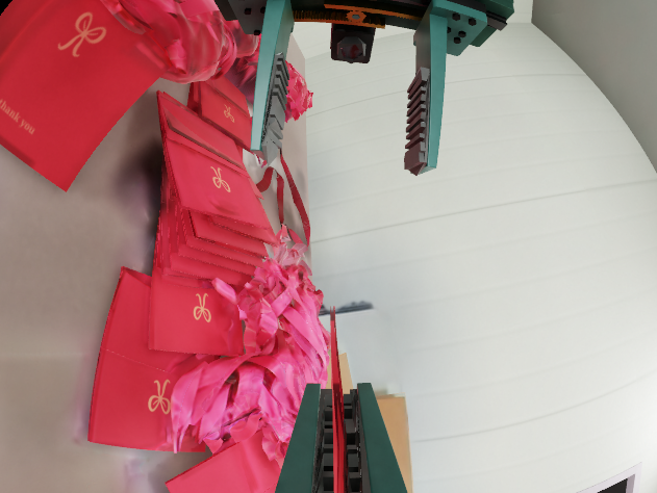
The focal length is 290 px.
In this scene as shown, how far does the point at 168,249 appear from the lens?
0.240m

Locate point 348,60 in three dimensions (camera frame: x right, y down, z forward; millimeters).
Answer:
(11, -110, 146)

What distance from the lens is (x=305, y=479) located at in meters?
0.039

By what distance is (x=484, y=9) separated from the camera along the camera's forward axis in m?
0.087

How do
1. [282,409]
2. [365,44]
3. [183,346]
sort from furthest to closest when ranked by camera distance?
[282,409], [183,346], [365,44]

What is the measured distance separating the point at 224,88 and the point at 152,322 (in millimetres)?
368

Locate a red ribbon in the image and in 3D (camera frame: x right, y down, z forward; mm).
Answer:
(296,200), at (-71, -103, 628)

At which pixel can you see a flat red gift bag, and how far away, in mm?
(195, 322), 259 mm

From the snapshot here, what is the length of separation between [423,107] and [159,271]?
0.804ft

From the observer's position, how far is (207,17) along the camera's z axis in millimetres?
188

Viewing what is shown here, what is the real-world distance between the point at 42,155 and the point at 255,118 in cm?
17.3

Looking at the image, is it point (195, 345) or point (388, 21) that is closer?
point (388, 21)

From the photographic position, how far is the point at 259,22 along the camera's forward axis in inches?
4.47

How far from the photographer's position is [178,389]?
0.200 meters

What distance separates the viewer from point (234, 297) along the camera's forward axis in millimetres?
286

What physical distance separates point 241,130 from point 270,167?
123 mm

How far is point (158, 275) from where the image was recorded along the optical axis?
230 millimetres

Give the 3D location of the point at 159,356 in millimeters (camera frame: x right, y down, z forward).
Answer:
(-149, 94, 209)

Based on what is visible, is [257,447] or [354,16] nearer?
[354,16]
